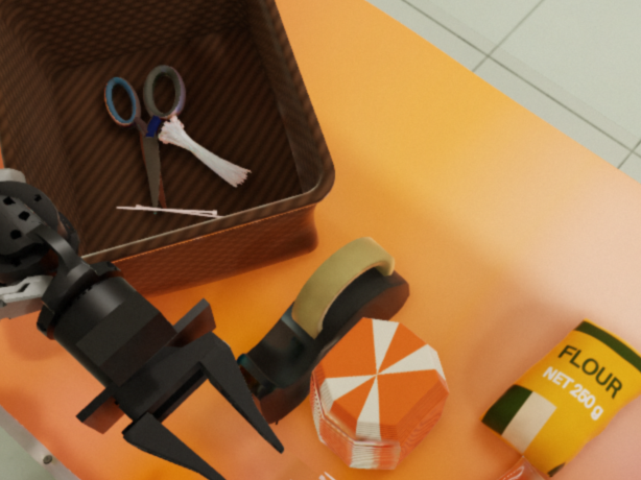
**Tell me how long the yellow flour packet is, end to end. In centimetres, please.**
14.7 centimeters

**Find the true width of the yellow flour packet. In centimetres, please.**
8.7 centimeters

**Measure how far the yellow flour packet near (547, 403) and the scissors near (148, 152) are from each other. In centimetres, please.**
48.2 centimeters

**Camera distance of the scissors (centimetres)?**
86.9 centimeters

